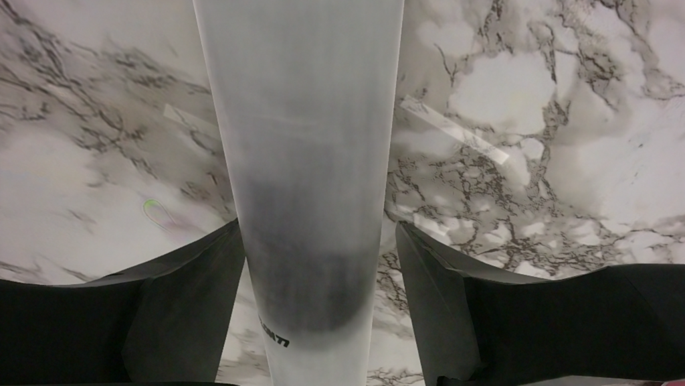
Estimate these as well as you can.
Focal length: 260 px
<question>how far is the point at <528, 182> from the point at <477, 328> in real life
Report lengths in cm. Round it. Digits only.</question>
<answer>13</answer>
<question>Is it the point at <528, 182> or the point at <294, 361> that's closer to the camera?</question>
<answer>point at <294, 361></answer>
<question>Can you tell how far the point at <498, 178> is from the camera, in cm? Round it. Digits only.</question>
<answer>16</answer>
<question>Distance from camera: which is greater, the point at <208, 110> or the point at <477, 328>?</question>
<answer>point at <208, 110></answer>
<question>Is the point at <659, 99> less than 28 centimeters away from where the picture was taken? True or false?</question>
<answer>True</answer>
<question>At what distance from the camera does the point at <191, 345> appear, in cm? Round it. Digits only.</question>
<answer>9</answer>
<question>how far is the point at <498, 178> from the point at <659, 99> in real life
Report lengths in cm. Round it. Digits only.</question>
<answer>9</answer>
